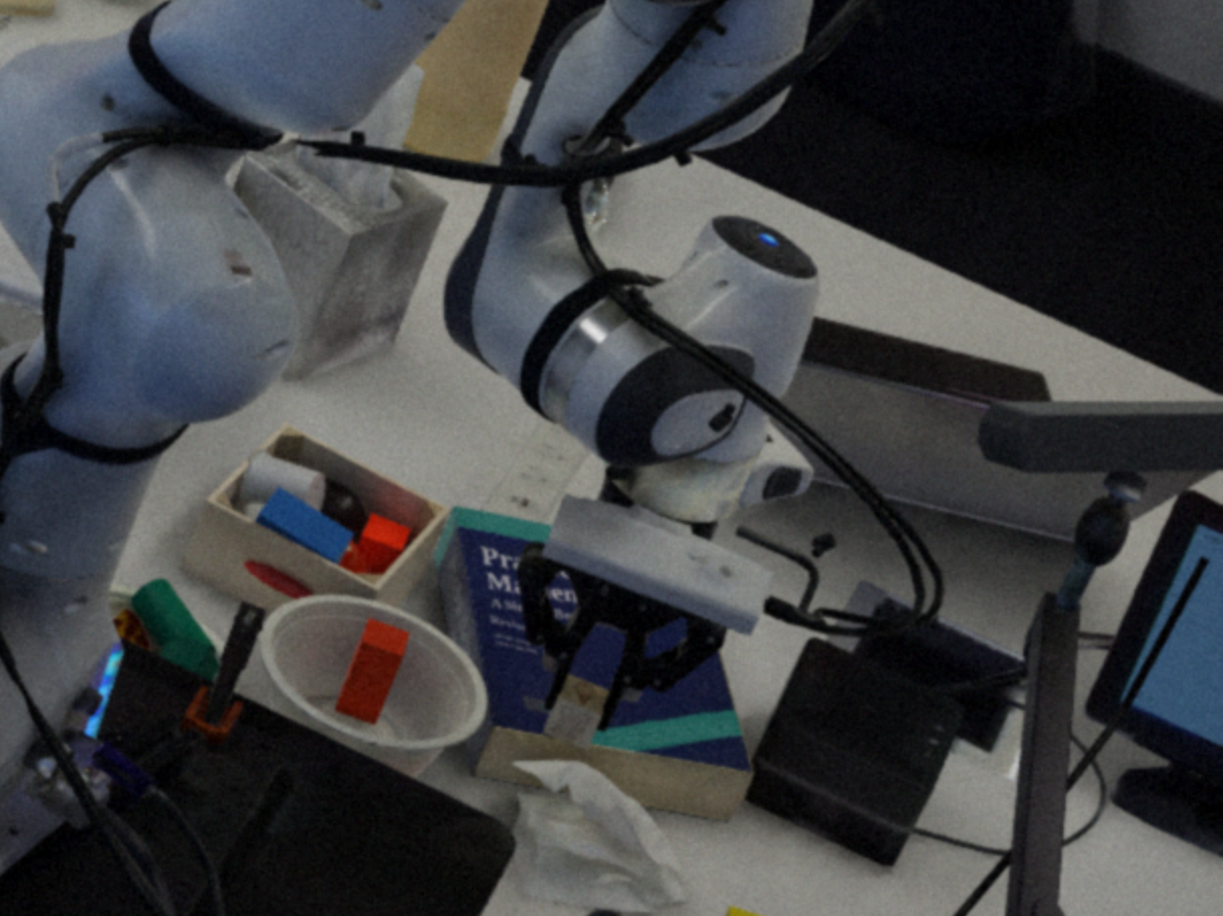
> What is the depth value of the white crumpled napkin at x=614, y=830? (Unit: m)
2.91 m
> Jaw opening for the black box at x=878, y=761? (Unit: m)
0.12 m
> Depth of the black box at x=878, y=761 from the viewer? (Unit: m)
3.03 m
